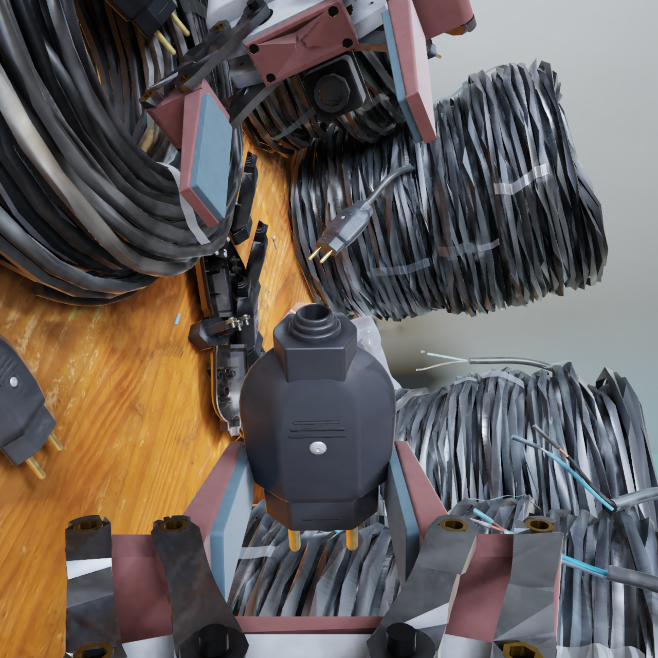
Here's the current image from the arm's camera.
Input: For this image, determine the depth of the open black housing at pixel <227, 401>. Reply in plain English.
Output: The camera's distance to the open black housing at pixel <227, 401> comes out to 53.8 centimeters.
Input: camera to the black plug at pixel <325, 396> distance pls
Reply in plain English.
Output: The black plug at pixel <325, 396> lies at roughly 17.2 centimeters from the camera.
Input: From where this photo was taken, how far away is the spot at pixel <119, 547>? Reply in plain English.
Output: The camera is separated from the spot at pixel <119, 547> by 14.1 centimeters.
Input: how far between the open black housing at pixel <227, 401> and the spot at pixel <357, 646>
Reply in plain English.
Output: The actual distance between the open black housing at pixel <227, 401> and the spot at pixel <357, 646> is close to 43.9 centimeters.
Input: The spot at pixel <35, 66> is how far from the camera? Reply in plain English.
Output: From the viewpoint of this photo, the spot at pixel <35, 66> is 26.8 centimeters away.
Input: More than 20 centimeters between the camera and the spot at pixel <357, 646>? Answer yes or no.
Output: No.
Input: The spot at pixel <321, 297> and the spot at pixel <28, 508>: which is further from the camera? Reply in plain English.
Output: In terms of distance to the camera, between the spot at pixel <321, 297> and the spot at pixel <28, 508> the larger belongs to the spot at pixel <321, 297>.
Input: If I'm looking through this camera, how far away is the spot at pixel <325, 316>? Reply in plain English.
Output: Along the camera's viewing axis, the spot at pixel <325, 316> is 17.5 centimeters out.
